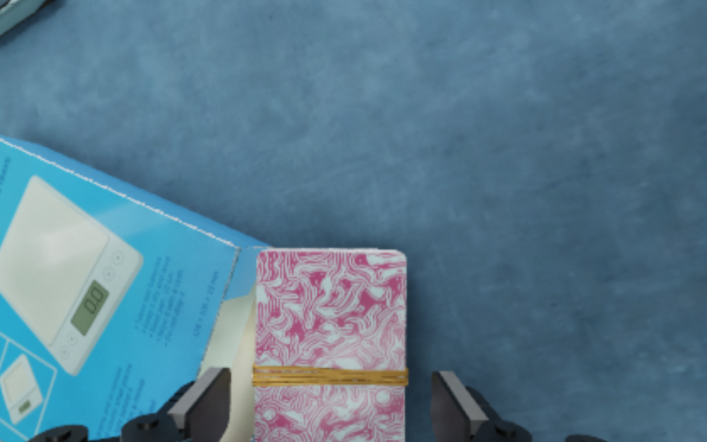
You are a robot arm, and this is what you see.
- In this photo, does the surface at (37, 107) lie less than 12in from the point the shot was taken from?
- Yes.
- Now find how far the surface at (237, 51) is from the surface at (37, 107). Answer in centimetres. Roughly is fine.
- About 14cm.
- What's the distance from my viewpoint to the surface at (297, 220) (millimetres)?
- About 178mm.
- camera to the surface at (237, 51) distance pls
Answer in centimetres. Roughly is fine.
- About 19cm.
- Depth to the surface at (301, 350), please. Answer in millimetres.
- About 148mm.
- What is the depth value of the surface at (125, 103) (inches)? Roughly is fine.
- About 8in.
